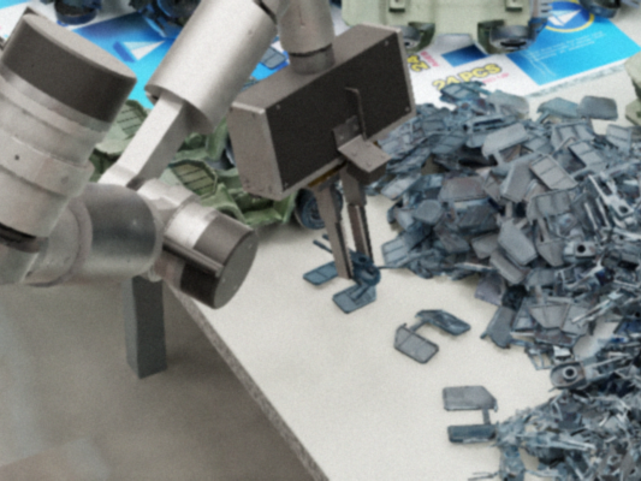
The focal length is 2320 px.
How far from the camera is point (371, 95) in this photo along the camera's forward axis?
1836mm

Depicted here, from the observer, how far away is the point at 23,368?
2998mm

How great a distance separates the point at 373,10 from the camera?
225.2 cm

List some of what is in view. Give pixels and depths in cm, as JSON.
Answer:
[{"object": "loose dark grey panel", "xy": [455, 402], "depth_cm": 187.9}]

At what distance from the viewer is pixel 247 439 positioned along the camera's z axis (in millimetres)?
2891

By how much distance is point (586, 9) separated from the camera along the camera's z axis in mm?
2323

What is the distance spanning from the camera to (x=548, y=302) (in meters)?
1.95

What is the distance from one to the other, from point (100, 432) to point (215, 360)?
195mm

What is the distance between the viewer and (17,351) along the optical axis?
3025mm

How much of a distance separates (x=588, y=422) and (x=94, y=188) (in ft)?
1.80

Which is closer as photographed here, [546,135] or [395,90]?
[395,90]

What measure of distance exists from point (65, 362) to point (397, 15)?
37.13 inches

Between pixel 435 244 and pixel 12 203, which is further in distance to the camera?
pixel 435 244

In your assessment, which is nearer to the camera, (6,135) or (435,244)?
(6,135)

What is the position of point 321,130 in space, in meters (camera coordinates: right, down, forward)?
(0.001, -0.086, 1.805)

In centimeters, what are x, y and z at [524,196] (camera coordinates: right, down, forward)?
(17.7, -3.8, 200.4)

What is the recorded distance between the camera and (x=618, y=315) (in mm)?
1931

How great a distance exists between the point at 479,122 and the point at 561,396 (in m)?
0.37
